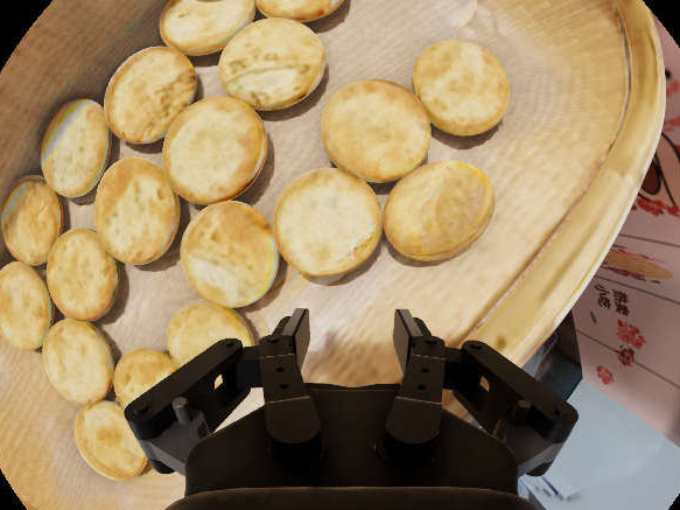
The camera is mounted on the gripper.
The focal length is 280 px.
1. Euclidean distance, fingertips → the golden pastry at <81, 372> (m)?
From the end effector fingertips to the golden pastry at <81, 372> it is 0.290m.
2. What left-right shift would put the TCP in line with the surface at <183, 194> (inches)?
The off-center distance of the surface at <183, 194> from the gripper centerline is 5.5in to the left.
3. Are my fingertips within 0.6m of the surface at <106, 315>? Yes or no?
Yes
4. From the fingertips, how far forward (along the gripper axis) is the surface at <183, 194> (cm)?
Along the gripper's pointing direction, the surface at <183, 194> lies ahead of the fingertips by 6.4cm.
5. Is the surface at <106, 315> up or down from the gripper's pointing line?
In the gripper frame, pointing straight at the surface at <106, 315> requires the gripper to move down.
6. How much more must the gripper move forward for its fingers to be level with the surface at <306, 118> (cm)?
Along the tool axis, the surface at <306, 118> sits beyond the tool tip by 11.2cm.
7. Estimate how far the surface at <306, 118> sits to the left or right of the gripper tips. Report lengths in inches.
Laterally, the surface at <306, 118> lies away from the gripper tips by 1.6in to the left.
